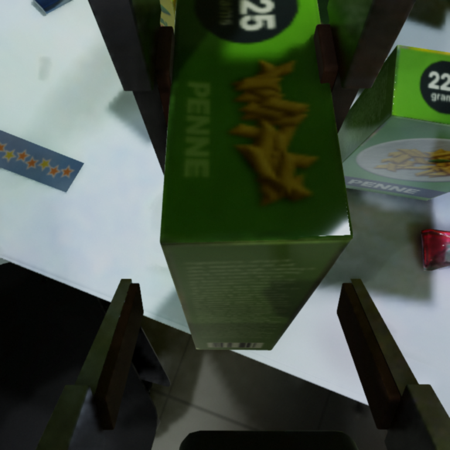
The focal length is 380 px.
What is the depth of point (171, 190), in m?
0.074
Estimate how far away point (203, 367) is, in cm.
102.9
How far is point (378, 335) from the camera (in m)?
0.116
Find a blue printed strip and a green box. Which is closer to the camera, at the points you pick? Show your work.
Blue printed strip: at (43, 159), depth ≈ 34.1 cm
Green box: at (239, 85), depth ≈ 8.7 cm
Comparison: 8.7 < 34.1
Closer: green box
